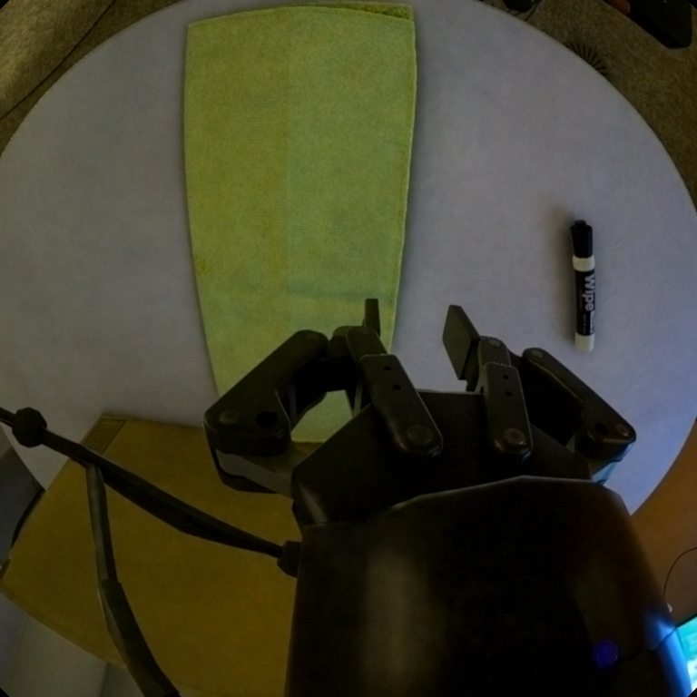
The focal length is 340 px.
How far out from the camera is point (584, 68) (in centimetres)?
14.2

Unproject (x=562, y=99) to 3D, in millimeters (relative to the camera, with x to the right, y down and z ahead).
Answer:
(156, -182, 161)

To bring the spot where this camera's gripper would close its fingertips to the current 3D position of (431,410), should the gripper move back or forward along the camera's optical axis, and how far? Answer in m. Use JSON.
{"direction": "back", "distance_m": 0.078}

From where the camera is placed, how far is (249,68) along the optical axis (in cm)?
15.7

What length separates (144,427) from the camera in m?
0.332

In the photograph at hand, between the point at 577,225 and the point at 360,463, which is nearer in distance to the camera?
the point at 360,463

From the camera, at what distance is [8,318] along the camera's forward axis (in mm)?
275

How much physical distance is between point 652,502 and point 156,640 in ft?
5.723

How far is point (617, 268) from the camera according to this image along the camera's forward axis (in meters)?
0.226

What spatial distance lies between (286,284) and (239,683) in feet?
0.942

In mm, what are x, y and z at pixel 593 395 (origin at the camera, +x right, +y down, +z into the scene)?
(88, 17, 97)

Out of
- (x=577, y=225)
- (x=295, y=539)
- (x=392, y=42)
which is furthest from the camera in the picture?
(x=295, y=539)

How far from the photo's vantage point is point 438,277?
0.245 meters

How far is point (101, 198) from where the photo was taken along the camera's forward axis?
0.210 meters

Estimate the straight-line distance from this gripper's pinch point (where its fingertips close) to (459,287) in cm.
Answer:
9.9

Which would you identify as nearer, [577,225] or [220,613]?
[220,613]

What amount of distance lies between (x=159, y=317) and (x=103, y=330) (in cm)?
8.2

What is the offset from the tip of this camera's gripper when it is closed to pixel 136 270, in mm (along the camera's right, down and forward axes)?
(-218, -51, 76)

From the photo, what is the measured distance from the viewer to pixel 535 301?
0.250m

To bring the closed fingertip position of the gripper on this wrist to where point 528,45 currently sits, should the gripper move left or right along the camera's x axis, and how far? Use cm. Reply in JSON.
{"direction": "right", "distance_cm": 9.4}

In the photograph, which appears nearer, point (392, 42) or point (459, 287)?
point (392, 42)

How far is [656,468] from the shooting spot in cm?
39.6

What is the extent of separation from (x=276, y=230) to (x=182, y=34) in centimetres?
17.8

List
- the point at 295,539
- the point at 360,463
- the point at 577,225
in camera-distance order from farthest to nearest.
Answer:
the point at 295,539 > the point at 577,225 > the point at 360,463

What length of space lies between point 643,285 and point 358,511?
34.2 cm

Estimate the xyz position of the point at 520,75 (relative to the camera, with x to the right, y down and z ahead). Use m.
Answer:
(0.120, -0.190, 0.157)

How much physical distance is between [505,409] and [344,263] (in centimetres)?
17.1
